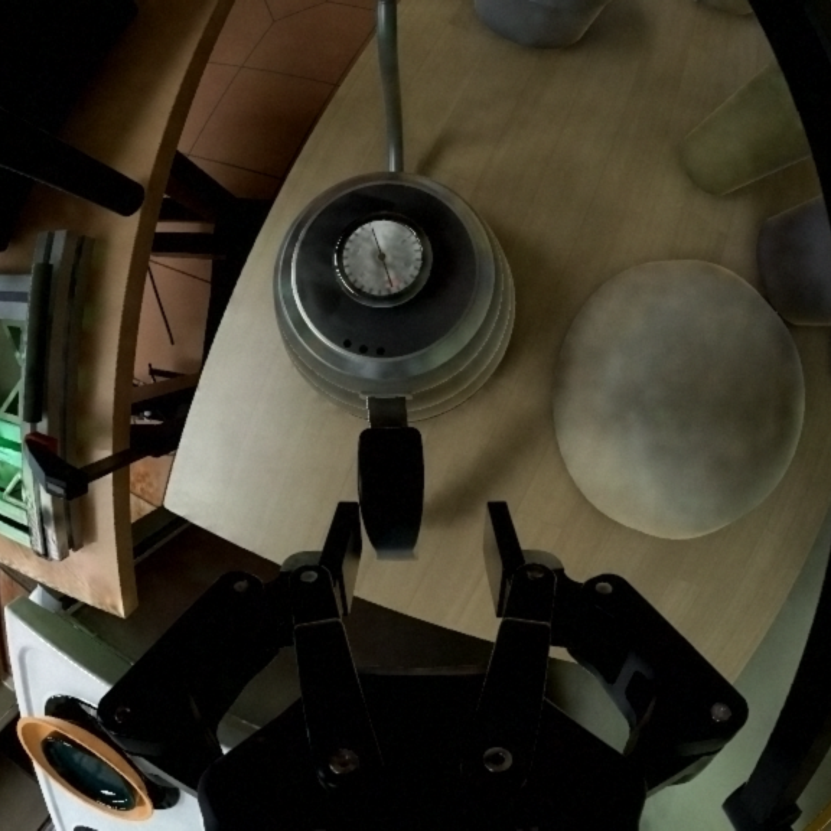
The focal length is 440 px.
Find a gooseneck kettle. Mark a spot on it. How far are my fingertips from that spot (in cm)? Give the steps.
Where the fingertips would meet: pixel (422, 521), depth: about 15.9 cm
Gooseneck kettle: pixel (380, 446), depth: about 16.6 cm
Ahead = object depth - fingertip depth = 16.6 - 15.9 = 0.7 cm
Right of the fingertips: about -1.6 cm
Down from the fingertips: about -2.7 cm
Total distance = sqrt(ahead^2 + right^2 + down^2) = sqrt(0.7^2 + (-1.6)^2 + (-2.7)^2) = 3.2 cm
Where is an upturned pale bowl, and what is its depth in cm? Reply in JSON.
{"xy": [649, 393], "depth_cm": 20.7}
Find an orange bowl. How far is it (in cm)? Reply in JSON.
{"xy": [33, 727], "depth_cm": 27.3}
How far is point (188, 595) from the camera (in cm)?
48.6
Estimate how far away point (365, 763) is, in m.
0.058
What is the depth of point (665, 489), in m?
0.214
